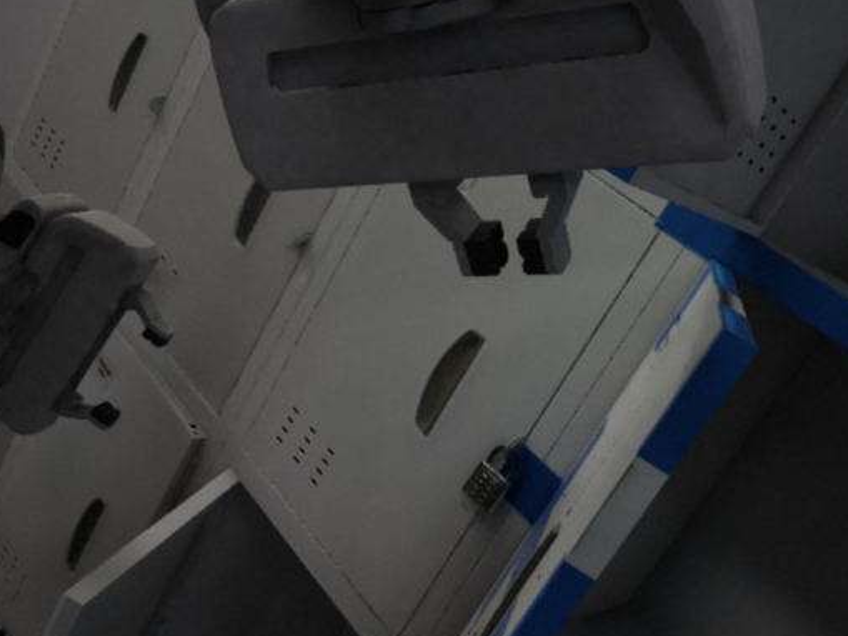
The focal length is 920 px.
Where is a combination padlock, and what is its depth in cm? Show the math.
Location: (487, 490)
Opposite edges: (476, 466), (509, 489)
Span in the image = √((509 − 476)² + (489 − 466)²) = 40 px
True span ≈ 3.6 cm
Depth = focal length × true span / span in the image = 920 × 3.6 / 40 = 82.8 cm
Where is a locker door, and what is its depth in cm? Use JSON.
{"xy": [630, 458], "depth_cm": 46.6}
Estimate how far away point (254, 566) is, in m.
1.213
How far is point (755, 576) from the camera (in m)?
1.099
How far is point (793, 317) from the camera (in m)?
0.984
